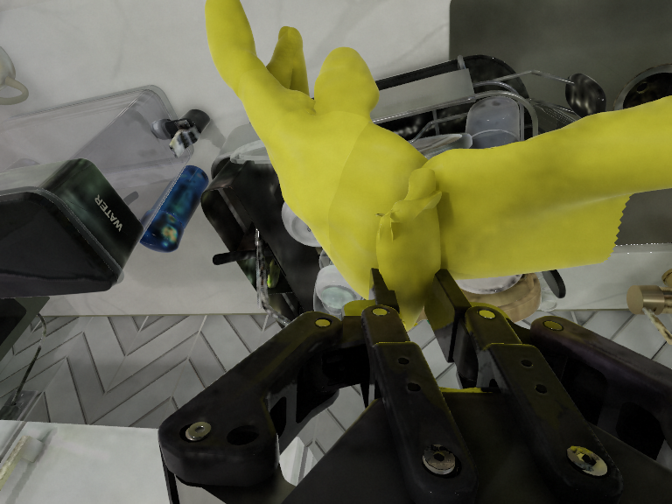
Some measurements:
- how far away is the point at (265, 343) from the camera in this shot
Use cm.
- roughly 10.8 centimeters
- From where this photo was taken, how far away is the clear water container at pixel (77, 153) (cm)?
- roughly 40.9 centimeters
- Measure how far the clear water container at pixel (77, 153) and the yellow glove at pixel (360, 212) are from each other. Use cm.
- roughly 38.9 centimeters
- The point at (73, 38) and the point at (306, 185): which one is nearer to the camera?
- the point at (306, 185)
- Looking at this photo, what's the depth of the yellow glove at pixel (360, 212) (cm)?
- roughly 14.2 centimeters
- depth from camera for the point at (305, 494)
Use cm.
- roughly 7.0 centimeters
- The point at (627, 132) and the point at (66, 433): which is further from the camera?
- the point at (66, 433)
